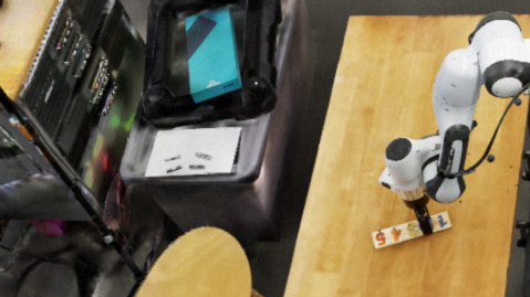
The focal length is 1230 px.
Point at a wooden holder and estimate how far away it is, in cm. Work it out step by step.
Position in the image: (407, 231)
Endpoints: (373, 240), (419, 227)
Apparent size = √((419 - 373)² + (240 - 227)²) = 48 px
Actual size ≈ 13.1 cm
Depth = focal length · actual size / apparent size = 1230 · 13.1 / 48 = 335.7 cm
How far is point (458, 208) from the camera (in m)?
3.368
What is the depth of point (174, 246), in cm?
345.4
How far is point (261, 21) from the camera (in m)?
4.281
